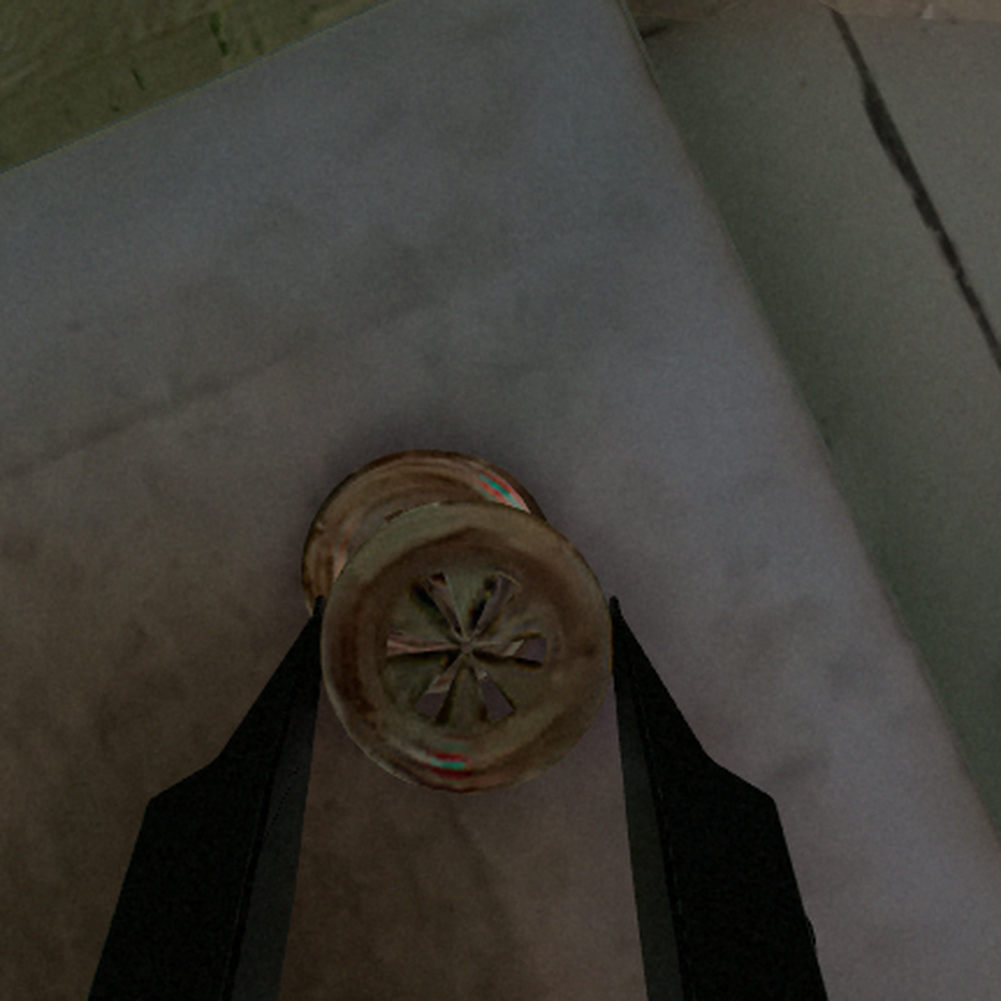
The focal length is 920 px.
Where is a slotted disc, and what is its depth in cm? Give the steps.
Pixel: (508, 545)
Edges: (465, 498), (465, 794)
Apparent span = 794 - 498 = 296 px
Physical span: about 3.8 cm
Depth = focal length * physical span / apparent span = 920 * 3.8 / 296 = 11.8 cm
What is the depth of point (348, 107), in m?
0.15
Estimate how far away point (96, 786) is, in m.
0.15
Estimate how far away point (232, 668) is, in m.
0.15
